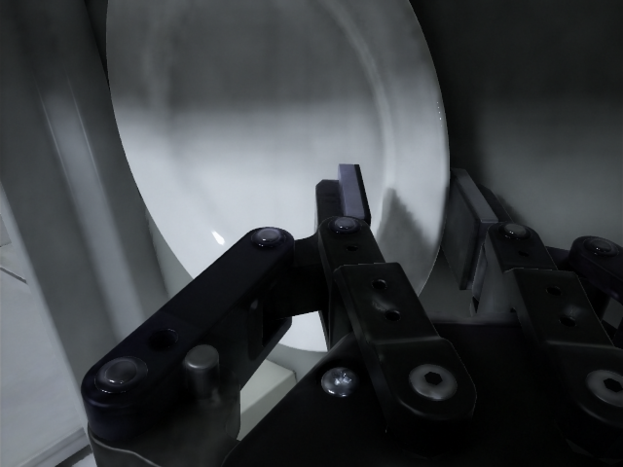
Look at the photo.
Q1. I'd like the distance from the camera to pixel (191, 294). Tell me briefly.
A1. About 10.1 cm from the camera.

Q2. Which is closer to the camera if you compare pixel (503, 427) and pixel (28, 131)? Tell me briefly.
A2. Pixel (503, 427).

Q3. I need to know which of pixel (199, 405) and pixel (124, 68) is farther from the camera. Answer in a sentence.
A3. Pixel (124, 68) is the more distant one.

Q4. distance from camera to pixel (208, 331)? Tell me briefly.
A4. Looks like 9.2 cm.

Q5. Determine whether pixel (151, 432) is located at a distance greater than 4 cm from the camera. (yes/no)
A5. yes

